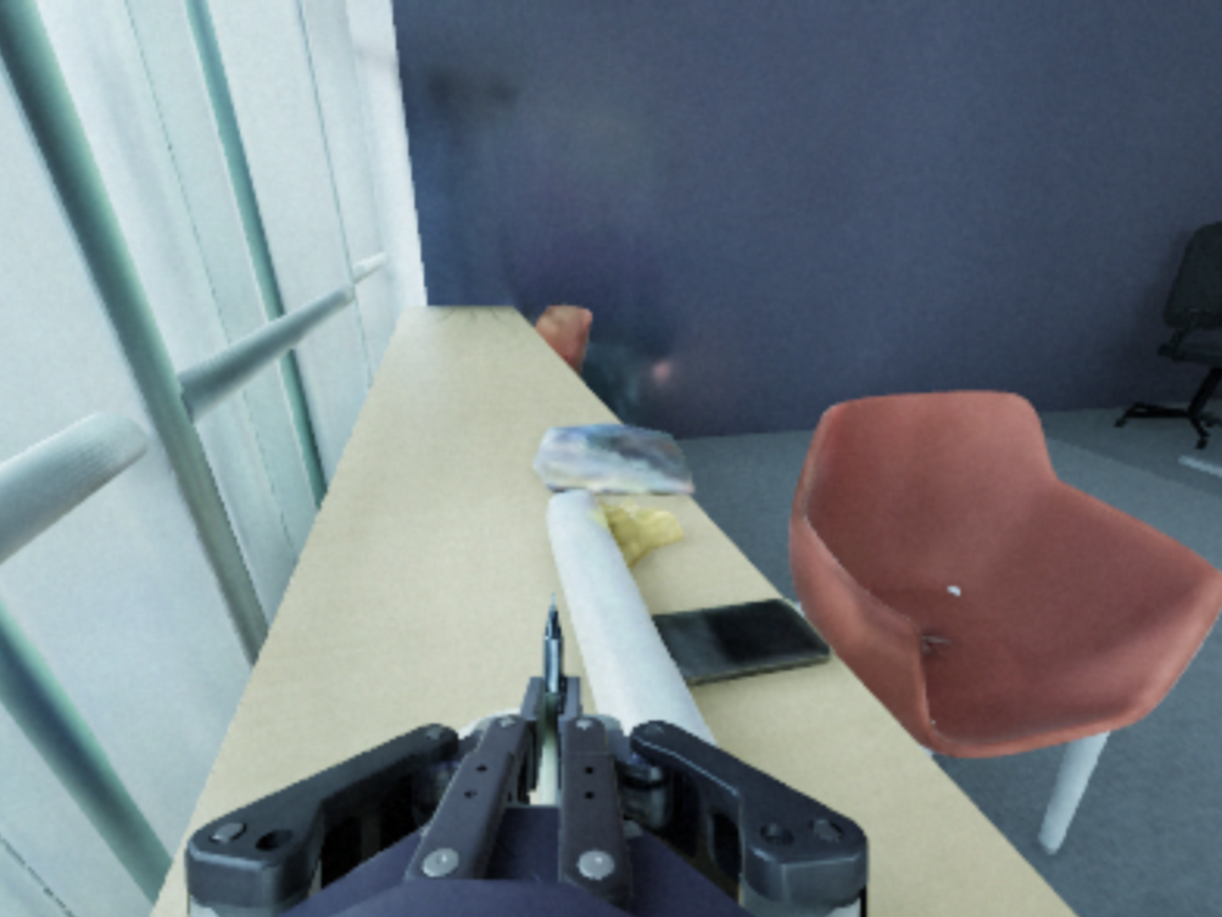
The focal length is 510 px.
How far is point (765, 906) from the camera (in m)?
0.091
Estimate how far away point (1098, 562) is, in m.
0.860
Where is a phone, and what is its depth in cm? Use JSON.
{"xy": [743, 631], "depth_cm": 42.8}
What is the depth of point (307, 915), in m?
0.081
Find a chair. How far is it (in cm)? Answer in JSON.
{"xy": [964, 494], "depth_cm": 103.3}
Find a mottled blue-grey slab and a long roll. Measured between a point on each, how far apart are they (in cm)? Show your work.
Mottled blue-grey slab: at (628, 447), depth: about 75.9 cm
Long roll: at (593, 566), depth: about 42.8 cm
Gap across the image: about 14.5 cm
Depth gap = 75.9 - 42.8 = 33.1 cm
Distance = sqrt(gap across the image^2 + depth gap^2) = sqrt(14.5^2 + 33.1^2) = 36.1 cm
